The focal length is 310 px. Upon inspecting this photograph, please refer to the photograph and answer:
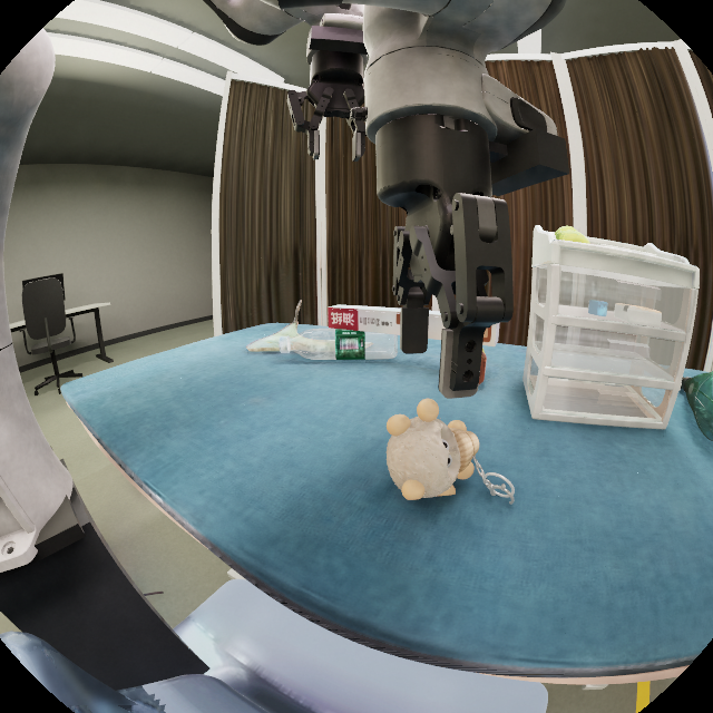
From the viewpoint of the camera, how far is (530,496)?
21.6cm

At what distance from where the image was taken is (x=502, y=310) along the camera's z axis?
128 millimetres

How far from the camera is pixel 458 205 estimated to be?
12.3 cm

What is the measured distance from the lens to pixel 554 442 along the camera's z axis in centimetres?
28.8

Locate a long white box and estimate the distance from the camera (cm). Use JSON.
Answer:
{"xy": [344, 313], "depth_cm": 58.0}

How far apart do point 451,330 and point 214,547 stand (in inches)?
8.31

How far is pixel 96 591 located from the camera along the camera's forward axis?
6.18 inches

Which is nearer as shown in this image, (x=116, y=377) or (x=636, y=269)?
(x=636, y=269)

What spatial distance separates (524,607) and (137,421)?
44.8 cm

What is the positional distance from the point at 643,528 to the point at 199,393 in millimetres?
556

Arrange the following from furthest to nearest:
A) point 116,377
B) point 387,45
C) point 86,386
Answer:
point 116,377, point 86,386, point 387,45

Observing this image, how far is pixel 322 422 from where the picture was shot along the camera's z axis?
0.36 meters

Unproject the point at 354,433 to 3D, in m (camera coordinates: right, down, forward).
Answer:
(-0.002, 0.084, 0.334)

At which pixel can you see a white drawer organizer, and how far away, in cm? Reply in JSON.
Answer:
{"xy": [604, 290], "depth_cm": 26.4}

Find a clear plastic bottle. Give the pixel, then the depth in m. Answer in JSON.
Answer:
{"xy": [319, 348], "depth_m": 0.579}

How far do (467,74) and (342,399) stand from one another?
0.39m

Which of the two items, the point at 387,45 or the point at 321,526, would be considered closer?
the point at 387,45

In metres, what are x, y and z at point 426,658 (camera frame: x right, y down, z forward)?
(0.036, 0.157, 0.105)

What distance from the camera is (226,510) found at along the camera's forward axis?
211 mm

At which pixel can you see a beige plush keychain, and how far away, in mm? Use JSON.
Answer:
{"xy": [436, 460], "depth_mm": 201}

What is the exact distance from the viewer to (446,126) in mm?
140
